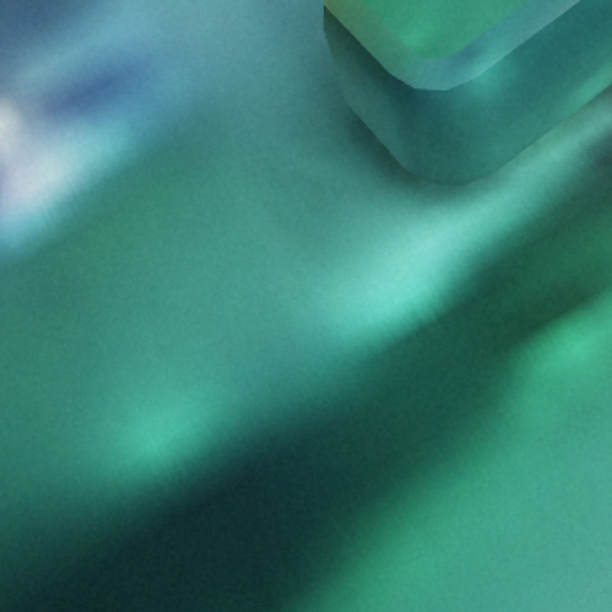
point <451, 156> depth estimate (mm)	266
3D distance between point <443, 114> and point <451, 156> (mm)	17
point-to-point distance point <400, 80>–point <513, 154> (mm)	39
camera-to-point <443, 114> distance (mm)	251
line length point <359, 55> to point <607, 43> (mm)	52
distance from camera to point <430, 105> (mm)	250
point <359, 55> depth (mm)	257
point <607, 43> z distance from camera (mm)	264
